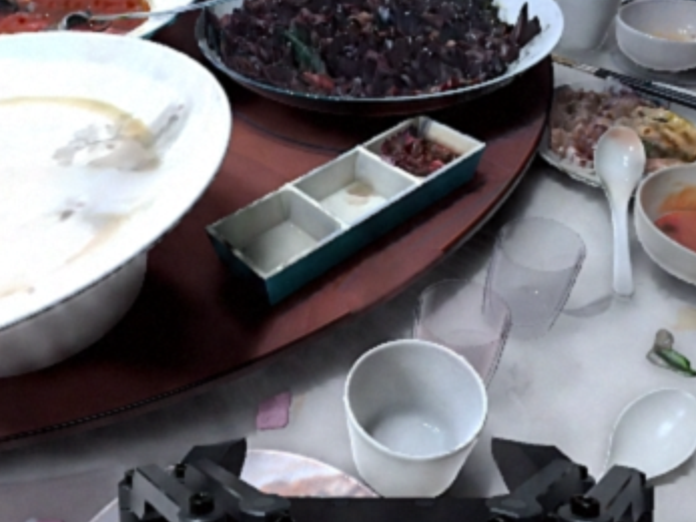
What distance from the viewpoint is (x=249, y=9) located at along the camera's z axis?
2.017ft

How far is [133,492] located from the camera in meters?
0.14

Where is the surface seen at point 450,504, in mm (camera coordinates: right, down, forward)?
(24, 58, 131)

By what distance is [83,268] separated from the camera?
0.26m

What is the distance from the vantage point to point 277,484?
0.31 metres

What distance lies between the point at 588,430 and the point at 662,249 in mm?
145

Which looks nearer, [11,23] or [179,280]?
[179,280]

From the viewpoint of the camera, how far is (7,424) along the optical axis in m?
0.30

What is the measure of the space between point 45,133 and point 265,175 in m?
0.17

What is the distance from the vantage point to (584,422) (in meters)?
0.36

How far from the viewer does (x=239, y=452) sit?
20.0cm

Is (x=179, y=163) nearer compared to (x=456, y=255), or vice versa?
(x=179, y=163)

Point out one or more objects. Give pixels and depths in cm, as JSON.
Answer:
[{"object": "white cup", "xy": [416, 442], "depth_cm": 33.7}, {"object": "white ceramic spoon", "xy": [644, 436], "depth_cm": 34.3}, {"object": "small glass", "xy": [516, 266], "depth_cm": 36.1}, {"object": "divided condiment tray", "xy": [360, 185], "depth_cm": 44.7}]

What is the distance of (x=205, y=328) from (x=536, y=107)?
374 mm

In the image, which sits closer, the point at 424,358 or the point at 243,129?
the point at 424,358

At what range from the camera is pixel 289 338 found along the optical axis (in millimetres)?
344

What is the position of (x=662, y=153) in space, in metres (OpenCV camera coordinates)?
(0.285, -0.095, 0.555)

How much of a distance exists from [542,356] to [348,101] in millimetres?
240
